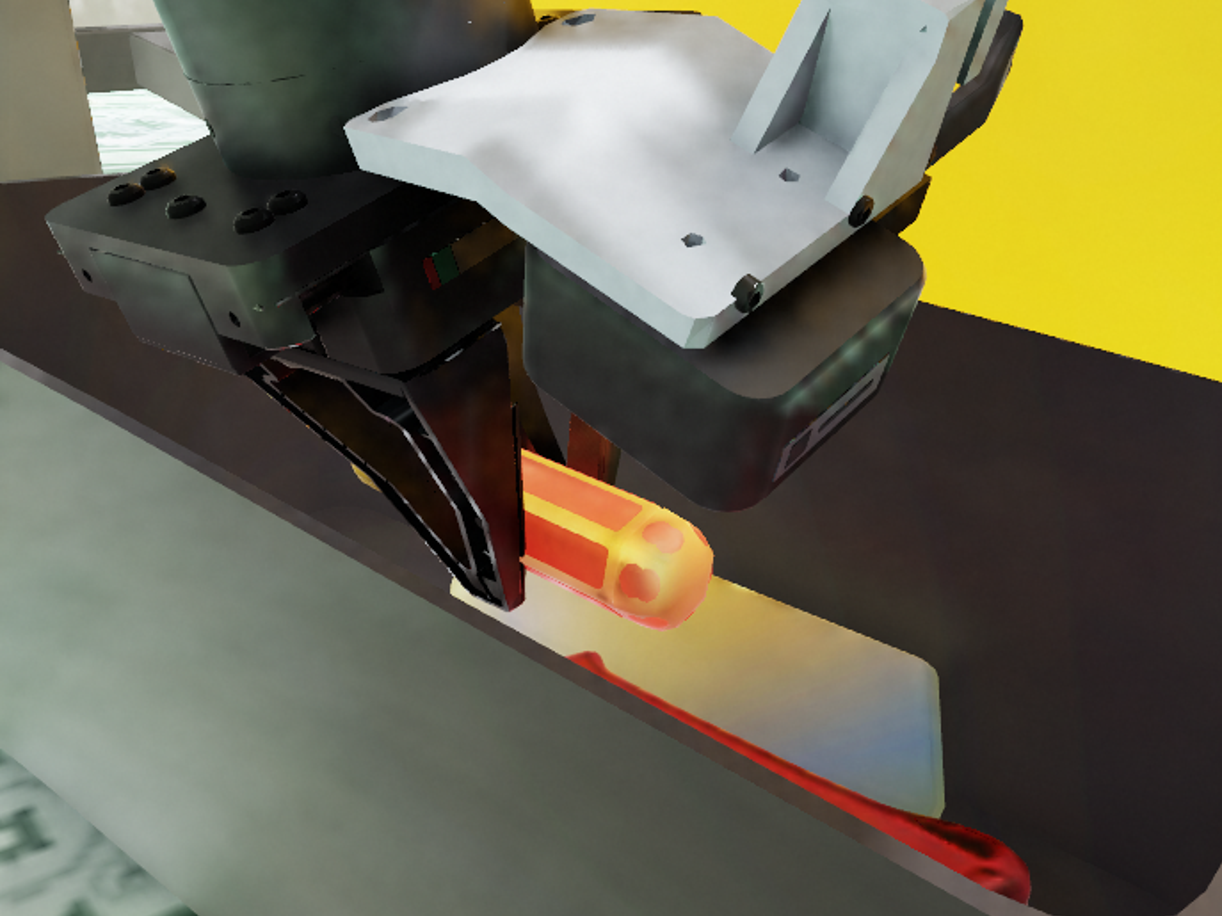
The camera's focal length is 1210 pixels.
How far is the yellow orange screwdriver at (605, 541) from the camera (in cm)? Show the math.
True span ≈ 2.2 cm
Endpoints: (582, 597), (626, 492)
Span in the image = sqrt((626 - 582)^2 + (597 - 492)^2) = 114 px
Depth = focal length * true span / span in the image = 1210 * 2.2 / 114 = 23.4 cm
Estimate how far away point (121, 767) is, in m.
0.23
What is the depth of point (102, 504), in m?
0.18
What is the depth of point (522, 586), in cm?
25.1
